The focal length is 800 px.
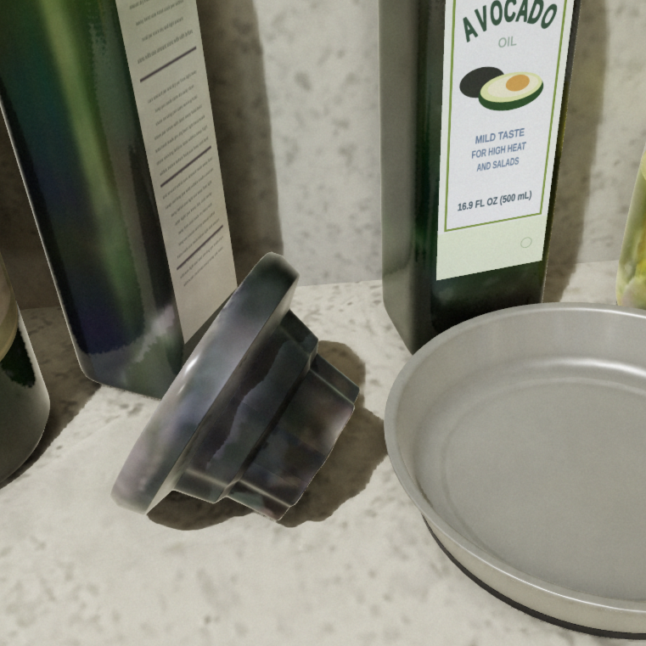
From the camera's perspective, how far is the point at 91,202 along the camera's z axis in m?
0.265

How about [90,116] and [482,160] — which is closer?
[90,116]

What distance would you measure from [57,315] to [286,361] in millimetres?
177

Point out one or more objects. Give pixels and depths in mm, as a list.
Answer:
- shallow metal dish (546, 431): 281 mm

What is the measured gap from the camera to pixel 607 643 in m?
0.220

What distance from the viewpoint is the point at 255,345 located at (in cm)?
22.1

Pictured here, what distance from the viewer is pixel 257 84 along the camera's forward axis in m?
0.321

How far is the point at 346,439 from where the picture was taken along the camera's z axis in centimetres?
29.1

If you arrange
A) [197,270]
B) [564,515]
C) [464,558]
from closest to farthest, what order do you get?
[464,558] < [564,515] < [197,270]

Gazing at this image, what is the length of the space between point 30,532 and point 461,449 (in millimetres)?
148

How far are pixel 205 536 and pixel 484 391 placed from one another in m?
0.114

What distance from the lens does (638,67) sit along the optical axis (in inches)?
12.85

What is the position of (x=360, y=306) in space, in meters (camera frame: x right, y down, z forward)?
(0.017, -0.007, 0.359)

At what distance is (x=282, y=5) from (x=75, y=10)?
0.101m

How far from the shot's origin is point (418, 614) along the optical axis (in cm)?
23.1

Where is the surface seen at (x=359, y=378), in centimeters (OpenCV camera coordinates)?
(1.4, 2.2, 31.9)

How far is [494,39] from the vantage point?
249 mm

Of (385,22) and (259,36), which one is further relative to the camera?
(259,36)
